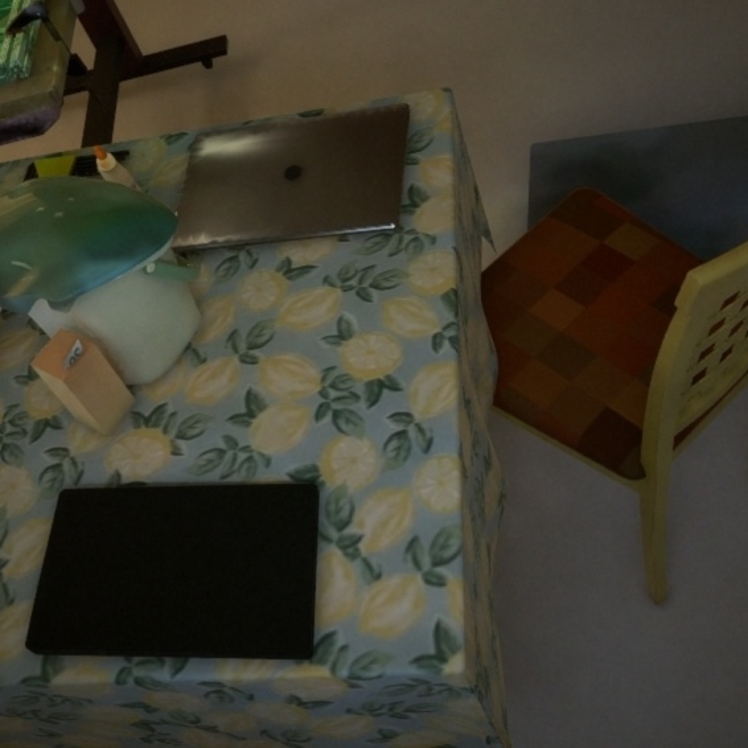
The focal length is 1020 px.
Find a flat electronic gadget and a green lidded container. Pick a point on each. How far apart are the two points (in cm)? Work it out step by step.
Flat electronic gadget: pixel (214, 210), depth ≈ 152.6 cm
Green lidded container: pixel (70, 242), depth ≈ 123.4 cm
Gap across the image ≈ 16.9 cm
Depth gap = 152.6 - 123.4 = 29.2 cm
Total distance = √(gap across the image² + depth gap²) = √(16.9² + 29.2²) = 33.7 cm
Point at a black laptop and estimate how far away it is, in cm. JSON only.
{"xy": [112, 590], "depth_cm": 120.0}
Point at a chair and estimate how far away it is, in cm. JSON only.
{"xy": [617, 390], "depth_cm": 153.2}
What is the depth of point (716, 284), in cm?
102.8
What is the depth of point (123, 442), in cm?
134.8
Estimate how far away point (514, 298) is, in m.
1.675
